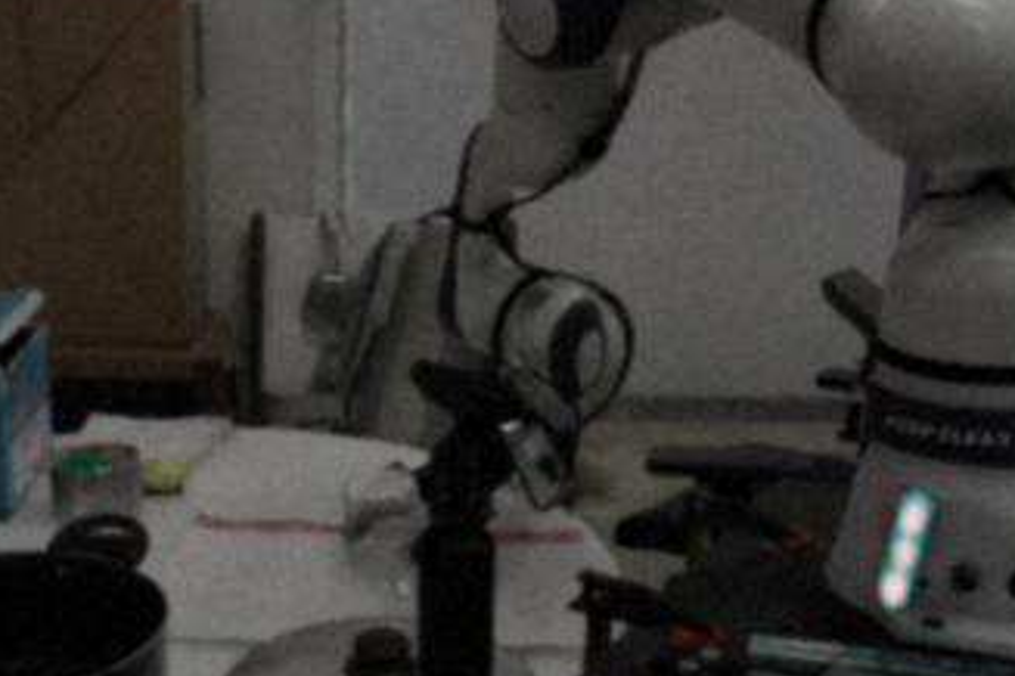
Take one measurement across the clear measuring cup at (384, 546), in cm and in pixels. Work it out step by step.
Physical size ≈ 11.4 cm
Edges: (384, 468), (384, 591)
Size in the image = 591 − 468 = 123 px
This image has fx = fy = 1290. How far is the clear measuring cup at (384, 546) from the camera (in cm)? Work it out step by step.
Distance from the camera = focal length × physical size / size in the image = 1290 × 11.4 / 123 = 119.6 cm
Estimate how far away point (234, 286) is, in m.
2.372
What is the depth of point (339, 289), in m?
2.078
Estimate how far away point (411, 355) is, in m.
1.967
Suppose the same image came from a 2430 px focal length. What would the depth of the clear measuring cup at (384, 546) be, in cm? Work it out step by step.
Distance from the camera = focal length × physical size / size in the image = 2430 × 11.4 / 123 = 225.2 cm
